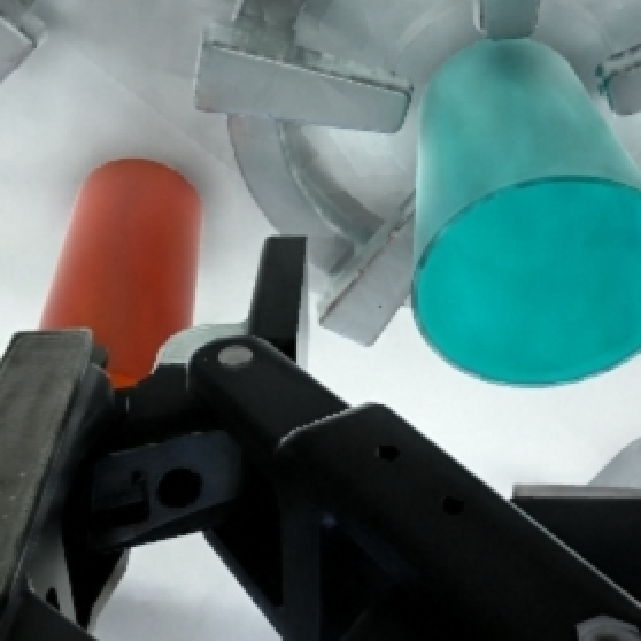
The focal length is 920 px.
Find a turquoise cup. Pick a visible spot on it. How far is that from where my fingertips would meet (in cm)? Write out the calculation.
Where the fingertips would meet: pixel (519, 263), depth ≈ 16.5 cm
Turquoise cup: pixel (545, 205), depth ≈ 21.4 cm
Ahead = object depth − fingertip depth = 21.4 − 16.5 = 4.9 cm
Right of the fingertips ≈ 1.8 cm
Down from the fingertips ≈ -1.4 cm
Distance = √(ahead² + right² + down²) = √(4.9² + 1.8² + (-1.4)²) = 5.4 cm
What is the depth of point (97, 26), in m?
0.22
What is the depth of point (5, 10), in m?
0.20
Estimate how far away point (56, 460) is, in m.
0.09
